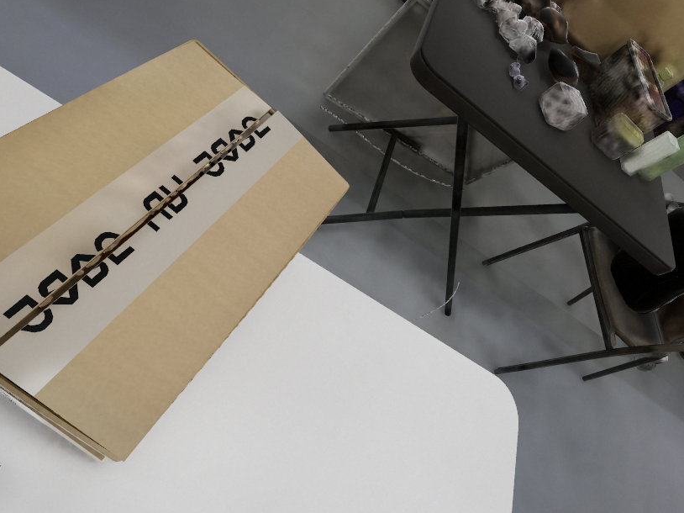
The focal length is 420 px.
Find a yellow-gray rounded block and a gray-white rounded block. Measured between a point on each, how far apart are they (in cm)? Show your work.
Yellow-gray rounded block: at (613, 134), depth ≈ 92.2 cm
Gray-white rounded block: at (565, 113), depth ≈ 84.2 cm
Difference across the image ≈ 15.3 cm
Depth difference = 92.2 − 84.2 = 8.0 cm
Total distance = √(difference across the image² + depth difference²) = √(15.3² + 8.0²) = 17.3 cm
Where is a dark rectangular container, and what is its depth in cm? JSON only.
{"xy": [613, 88], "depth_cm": 98.1}
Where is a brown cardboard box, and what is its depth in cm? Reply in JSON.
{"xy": [106, 208], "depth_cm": 20.5}
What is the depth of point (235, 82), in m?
0.274
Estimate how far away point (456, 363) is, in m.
0.428
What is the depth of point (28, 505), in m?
0.233
